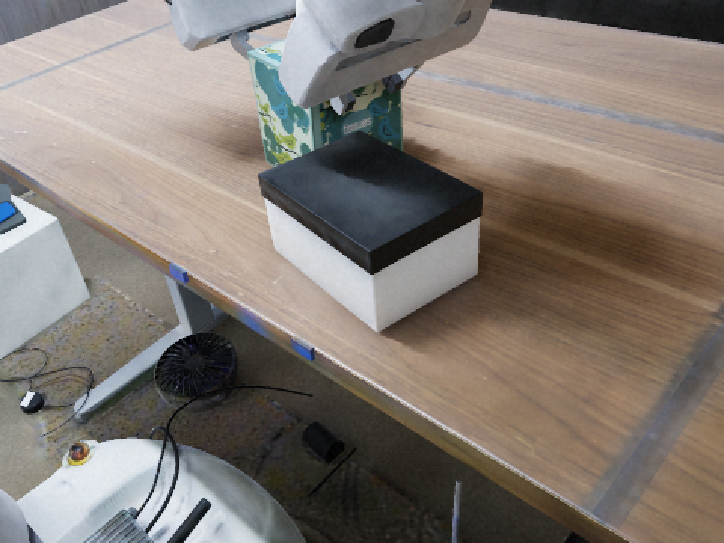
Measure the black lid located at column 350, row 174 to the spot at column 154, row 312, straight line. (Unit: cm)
151.1
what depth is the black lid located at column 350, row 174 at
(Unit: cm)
58.5
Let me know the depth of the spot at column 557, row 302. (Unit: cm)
56.0
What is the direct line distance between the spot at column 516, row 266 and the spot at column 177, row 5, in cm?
42.4
